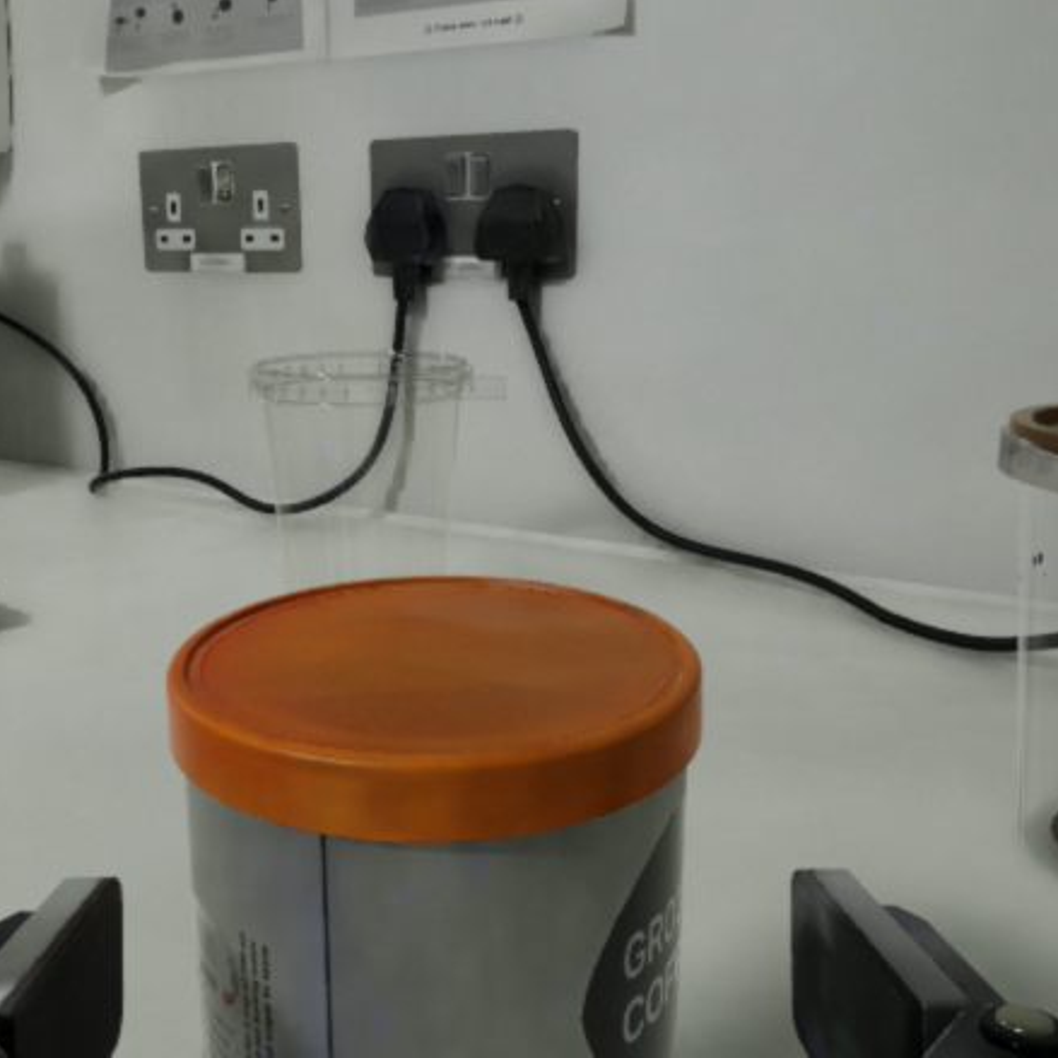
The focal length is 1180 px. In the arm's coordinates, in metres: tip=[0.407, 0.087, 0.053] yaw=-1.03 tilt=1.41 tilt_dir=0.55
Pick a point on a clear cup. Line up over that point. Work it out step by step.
Clear cup: pixel (333, 483)
Going straight down, the gripper lands: below the picture
Offset right in the picture ≈ -0.053 m
Offset up in the picture ≈ 0.351 m
Picture right, in the arm's axes = (cos(yaw), sin(yaw)) = (cos(-1.03), sin(-1.03)) = (0.515, -0.857)
Picture up, in the arm's axes = (-sin(yaw), cos(yaw)) = (0.857, 0.515)
Move = offset right × picture right + offset up × picture up = -0.053 × (0.515, -0.857) + 0.351 × (0.857, 0.515) = (0.274, 0.226) m
Target = tip + move = (0.407, 0.087) + (0.274, 0.226) = (0.681, 0.313) m
Length of the move = √(0.274² + 0.226²) = 0.355 m
Lined up to begin with (within 0.02 m)? 0.355 ≥ 0.02, so no
